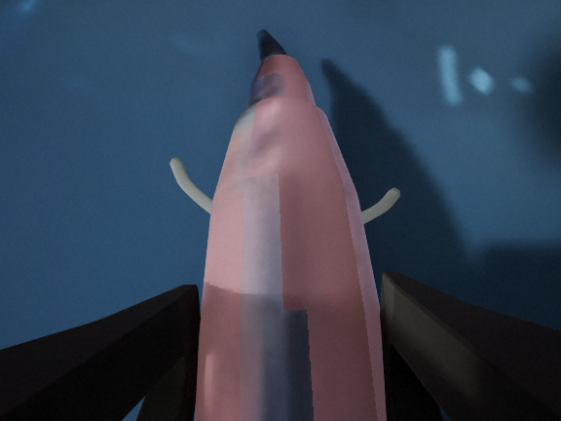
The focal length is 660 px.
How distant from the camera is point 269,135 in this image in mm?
127

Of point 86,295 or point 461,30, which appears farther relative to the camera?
point 86,295

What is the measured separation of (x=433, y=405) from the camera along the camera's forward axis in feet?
0.329

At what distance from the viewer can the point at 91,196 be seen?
0.652ft

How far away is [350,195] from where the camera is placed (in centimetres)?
12.5

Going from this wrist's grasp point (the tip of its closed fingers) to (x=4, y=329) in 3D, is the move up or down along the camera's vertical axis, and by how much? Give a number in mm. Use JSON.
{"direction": "down", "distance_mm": 20}

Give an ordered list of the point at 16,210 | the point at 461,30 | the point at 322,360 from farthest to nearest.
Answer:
the point at 16,210 > the point at 461,30 > the point at 322,360

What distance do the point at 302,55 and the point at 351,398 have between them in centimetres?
10.6

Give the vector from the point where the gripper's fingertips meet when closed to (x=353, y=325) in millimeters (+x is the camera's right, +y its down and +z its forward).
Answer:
(10, 1, -10)

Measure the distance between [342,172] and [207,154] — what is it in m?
0.074

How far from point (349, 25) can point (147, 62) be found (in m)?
0.056

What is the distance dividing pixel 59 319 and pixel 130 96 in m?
0.075

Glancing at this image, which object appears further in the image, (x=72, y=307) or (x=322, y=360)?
(x=72, y=307)

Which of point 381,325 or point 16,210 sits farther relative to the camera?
point 16,210

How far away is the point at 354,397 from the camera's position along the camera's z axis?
105mm

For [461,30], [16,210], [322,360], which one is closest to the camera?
[322,360]

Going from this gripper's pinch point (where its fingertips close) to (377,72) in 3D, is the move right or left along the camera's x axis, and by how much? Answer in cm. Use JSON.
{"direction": "right", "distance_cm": 2.5}

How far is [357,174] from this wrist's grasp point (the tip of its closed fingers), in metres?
0.080

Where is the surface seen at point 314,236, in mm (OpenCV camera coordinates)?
(6, 4, 115)

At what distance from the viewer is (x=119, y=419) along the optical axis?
2.99 inches

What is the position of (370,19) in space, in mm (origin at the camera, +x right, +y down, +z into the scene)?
(24, -51, 178)

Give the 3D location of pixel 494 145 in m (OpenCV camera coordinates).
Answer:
(0.061, -0.019, 0.187)

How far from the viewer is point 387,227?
7.76 inches

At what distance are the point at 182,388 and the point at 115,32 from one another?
0.366 feet

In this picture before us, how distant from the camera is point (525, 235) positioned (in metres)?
0.196

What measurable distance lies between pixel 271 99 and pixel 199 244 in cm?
7.9

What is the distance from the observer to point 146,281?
207 mm
